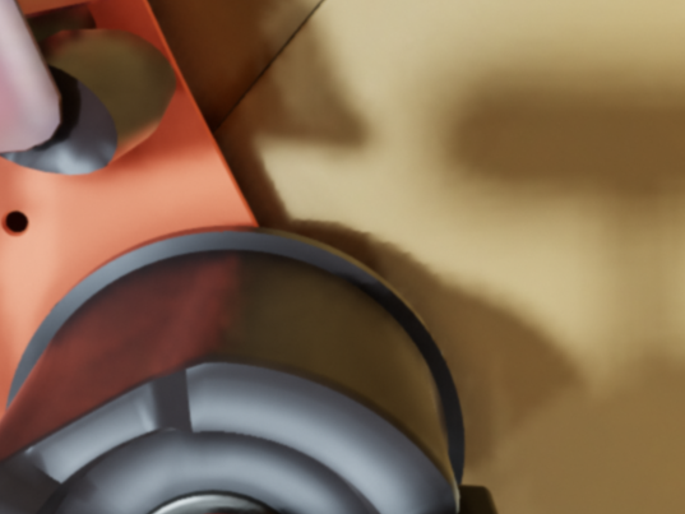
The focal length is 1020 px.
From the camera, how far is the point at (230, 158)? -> Somewhere near 7.4 in.
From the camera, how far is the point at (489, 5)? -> Somewhere near 7.1 in.
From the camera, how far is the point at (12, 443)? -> Somewhere near 5.4 in.
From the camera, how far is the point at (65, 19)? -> Somewhere near 5.7 in.
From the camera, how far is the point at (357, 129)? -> Somewhere near 7.4 in.
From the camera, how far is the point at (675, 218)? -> Somewhere near 7.6 in.
